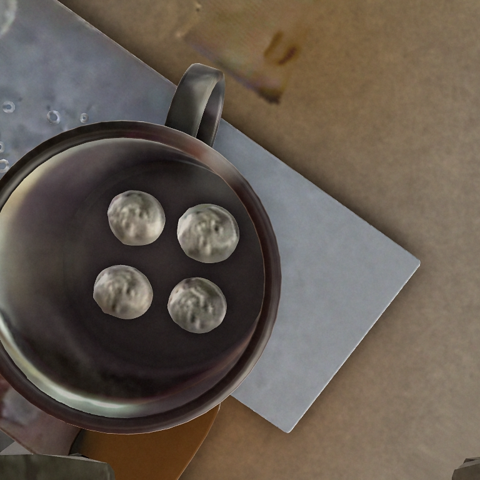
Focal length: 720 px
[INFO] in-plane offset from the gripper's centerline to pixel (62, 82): left by 3.2in, up by 0.5in
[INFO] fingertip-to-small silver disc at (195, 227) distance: 5.6in
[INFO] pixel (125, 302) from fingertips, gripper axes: left by 2.3in, down by 2.0in, forward by 4.9in
